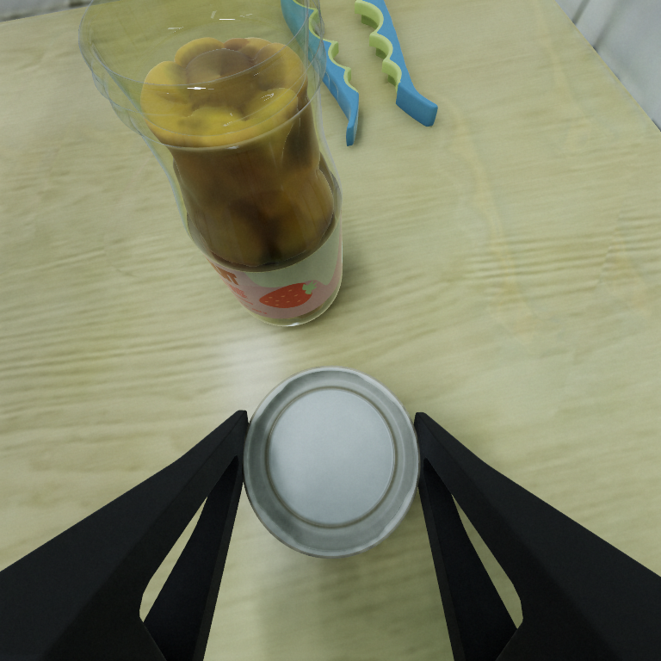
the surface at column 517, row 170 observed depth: 21.0 cm
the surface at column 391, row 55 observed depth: 23.3 cm
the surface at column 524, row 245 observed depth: 19.1 cm
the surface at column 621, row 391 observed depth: 16.0 cm
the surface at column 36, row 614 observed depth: 4.0 cm
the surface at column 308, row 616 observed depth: 13.4 cm
